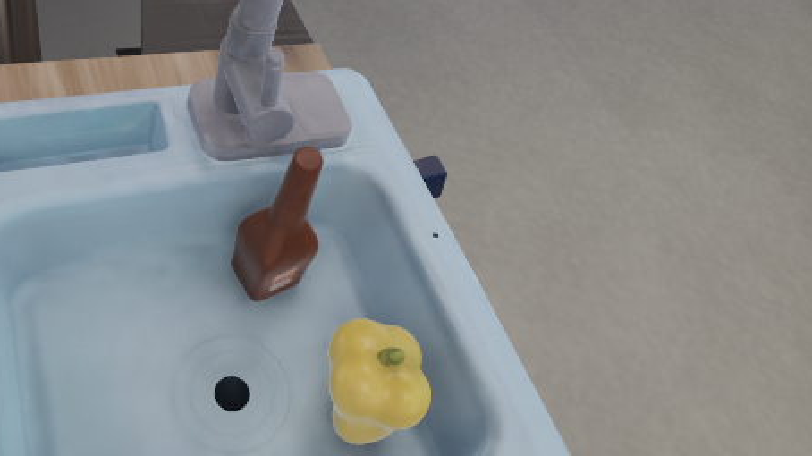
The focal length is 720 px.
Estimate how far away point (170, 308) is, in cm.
38.3
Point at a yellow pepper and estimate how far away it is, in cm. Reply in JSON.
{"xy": [378, 387], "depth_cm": 32.2}
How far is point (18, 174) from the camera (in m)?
0.348
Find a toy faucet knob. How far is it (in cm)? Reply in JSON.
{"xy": [265, 122], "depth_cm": 35.0}
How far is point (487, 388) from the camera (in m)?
0.339
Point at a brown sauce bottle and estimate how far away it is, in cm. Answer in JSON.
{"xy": [269, 269], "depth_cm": 36.7}
